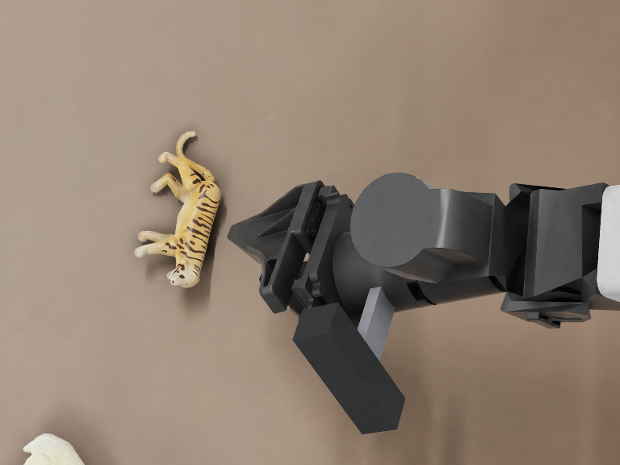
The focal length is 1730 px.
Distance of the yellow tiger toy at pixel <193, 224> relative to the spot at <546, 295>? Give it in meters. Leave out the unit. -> 0.33
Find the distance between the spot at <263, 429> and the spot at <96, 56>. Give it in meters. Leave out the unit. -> 0.31
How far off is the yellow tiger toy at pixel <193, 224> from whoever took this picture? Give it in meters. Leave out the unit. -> 1.26
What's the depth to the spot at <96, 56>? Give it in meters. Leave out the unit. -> 1.31
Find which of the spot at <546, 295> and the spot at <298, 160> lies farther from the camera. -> spot at <298, 160>
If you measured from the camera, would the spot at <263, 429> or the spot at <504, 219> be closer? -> spot at <504, 219>
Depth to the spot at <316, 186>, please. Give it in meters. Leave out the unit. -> 1.13
